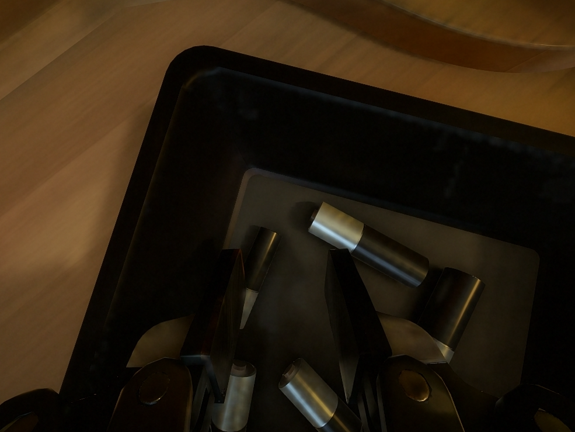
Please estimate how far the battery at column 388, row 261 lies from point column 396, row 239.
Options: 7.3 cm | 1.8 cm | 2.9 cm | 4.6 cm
1.8 cm
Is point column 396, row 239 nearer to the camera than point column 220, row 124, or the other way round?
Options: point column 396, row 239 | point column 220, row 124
point column 220, row 124
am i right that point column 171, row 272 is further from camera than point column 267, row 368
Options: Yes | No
No
